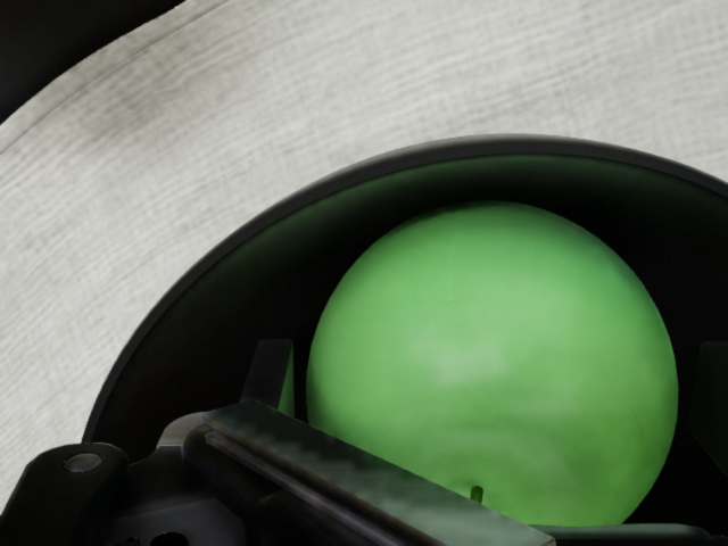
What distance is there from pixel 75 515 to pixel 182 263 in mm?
146

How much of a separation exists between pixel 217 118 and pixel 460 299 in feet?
0.383

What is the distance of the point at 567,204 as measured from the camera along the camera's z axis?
6.82 inches

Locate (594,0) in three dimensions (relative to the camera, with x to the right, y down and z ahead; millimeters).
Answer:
(64, -75, 210)

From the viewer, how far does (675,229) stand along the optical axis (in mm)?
164

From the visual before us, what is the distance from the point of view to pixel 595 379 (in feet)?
0.427

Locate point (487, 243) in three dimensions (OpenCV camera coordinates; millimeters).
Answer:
(23, -5, 140)

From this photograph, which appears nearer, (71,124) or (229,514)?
(229,514)

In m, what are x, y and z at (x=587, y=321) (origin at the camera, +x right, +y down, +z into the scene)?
(0.039, 0.008, 0.133)

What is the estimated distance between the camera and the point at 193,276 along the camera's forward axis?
0.448ft

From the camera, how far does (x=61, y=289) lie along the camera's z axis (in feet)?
0.772

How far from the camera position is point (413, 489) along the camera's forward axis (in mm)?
82

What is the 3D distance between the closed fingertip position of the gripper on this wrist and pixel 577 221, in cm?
4.1

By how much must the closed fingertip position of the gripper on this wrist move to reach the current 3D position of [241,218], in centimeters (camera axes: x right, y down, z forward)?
(-6.5, -3.6, 5.8)

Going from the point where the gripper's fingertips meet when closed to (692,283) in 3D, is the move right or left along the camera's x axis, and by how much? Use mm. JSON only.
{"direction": "right", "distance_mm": 51}

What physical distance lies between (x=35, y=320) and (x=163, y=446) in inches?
5.51

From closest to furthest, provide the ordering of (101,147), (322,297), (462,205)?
(462,205) < (322,297) < (101,147)

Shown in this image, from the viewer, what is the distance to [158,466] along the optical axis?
0.113 m

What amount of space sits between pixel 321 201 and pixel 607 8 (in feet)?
0.402

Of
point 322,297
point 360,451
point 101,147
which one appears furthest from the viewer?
point 101,147

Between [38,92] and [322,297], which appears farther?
[38,92]

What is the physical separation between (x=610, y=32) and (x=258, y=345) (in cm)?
13.6

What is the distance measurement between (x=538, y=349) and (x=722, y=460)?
5.1cm

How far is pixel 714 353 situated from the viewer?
152 mm

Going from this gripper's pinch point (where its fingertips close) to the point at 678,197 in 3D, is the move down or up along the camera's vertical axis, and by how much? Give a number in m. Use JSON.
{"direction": "up", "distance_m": 0.034}

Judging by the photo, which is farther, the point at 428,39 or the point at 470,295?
the point at 428,39

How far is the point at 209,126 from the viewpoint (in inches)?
8.70
